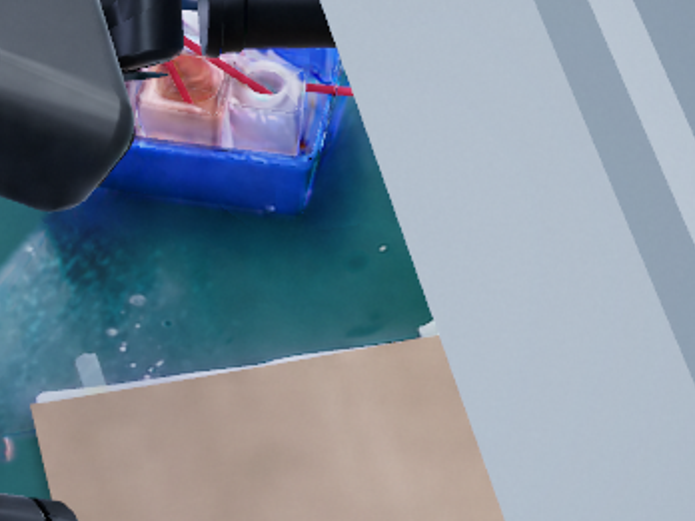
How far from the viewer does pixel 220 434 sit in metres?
2.418

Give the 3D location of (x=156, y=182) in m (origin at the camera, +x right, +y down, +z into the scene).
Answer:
(-0.136, -0.055, 2.578)

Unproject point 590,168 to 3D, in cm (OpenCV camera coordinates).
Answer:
(6.9, -2.6, 103.7)

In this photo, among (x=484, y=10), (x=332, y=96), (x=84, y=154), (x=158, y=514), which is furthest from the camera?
(x=332, y=96)

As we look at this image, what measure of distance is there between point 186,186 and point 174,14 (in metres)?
0.365

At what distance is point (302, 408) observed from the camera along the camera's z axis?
243.6 cm

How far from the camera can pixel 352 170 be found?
2613 mm

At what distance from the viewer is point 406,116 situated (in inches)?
43.85

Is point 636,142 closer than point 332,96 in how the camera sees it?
Yes

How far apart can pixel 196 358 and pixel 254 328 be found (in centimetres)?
4.9

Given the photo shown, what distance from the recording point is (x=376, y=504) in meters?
2.377

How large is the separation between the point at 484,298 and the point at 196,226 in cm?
152.1

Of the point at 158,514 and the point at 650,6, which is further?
the point at 158,514

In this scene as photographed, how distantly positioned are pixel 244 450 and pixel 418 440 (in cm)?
11.6

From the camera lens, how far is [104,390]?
2452 mm

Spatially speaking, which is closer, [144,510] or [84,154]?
[84,154]

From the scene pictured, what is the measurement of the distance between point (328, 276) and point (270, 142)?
10.4cm

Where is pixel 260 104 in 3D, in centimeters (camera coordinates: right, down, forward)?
(-6.1, -10.9, 252.6)

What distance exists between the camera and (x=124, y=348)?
2482mm

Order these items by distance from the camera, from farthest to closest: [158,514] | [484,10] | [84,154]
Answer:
[158,514]
[84,154]
[484,10]

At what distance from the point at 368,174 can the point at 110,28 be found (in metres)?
0.445

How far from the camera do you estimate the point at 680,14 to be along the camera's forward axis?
1.031m

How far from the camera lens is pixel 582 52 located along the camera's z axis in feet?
3.500
